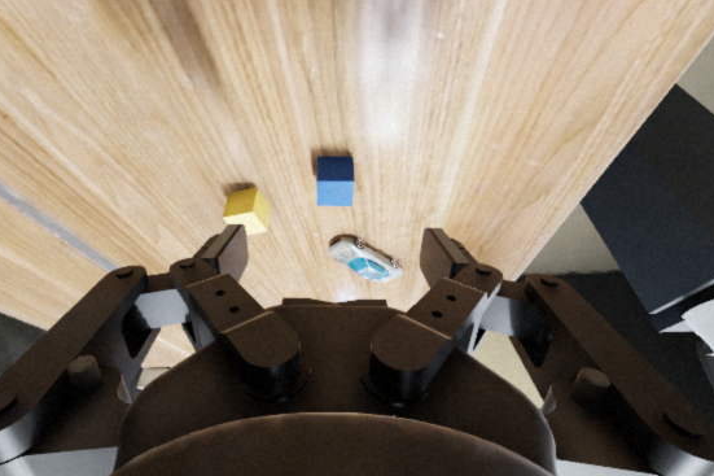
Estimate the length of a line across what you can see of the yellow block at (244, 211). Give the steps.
Actual span ≈ 3.5 cm
Edges: (224, 211), (269, 211)
Span in the image = 269 - 224 = 45 px
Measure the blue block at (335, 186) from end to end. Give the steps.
Actual span ≈ 3.5 cm
Edges: (335, 155), (335, 205)
Span in the image = 205 - 155 = 50 px
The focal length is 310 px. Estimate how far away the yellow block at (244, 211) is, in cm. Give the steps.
Depth = focal length * actual span / span in the image = 310 * 3.5 / 45 = 24.1 cm
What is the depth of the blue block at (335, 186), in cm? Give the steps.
Depth = focal length * actual span / span in the image = 310 * 3.5 / 50 = 21.7 cm
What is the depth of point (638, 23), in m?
0.15
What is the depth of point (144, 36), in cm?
15.7
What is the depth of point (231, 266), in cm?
12.8
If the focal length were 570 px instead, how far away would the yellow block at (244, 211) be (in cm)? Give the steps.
Depth = focal length * actual span / span in the image = 570 * 3.5 / 45 = 44.3 cm
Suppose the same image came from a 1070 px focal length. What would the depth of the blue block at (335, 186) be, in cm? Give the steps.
Depth = focal length * actual span / span in the image = 1070 * 3.5 / 50 = 74.9 cm
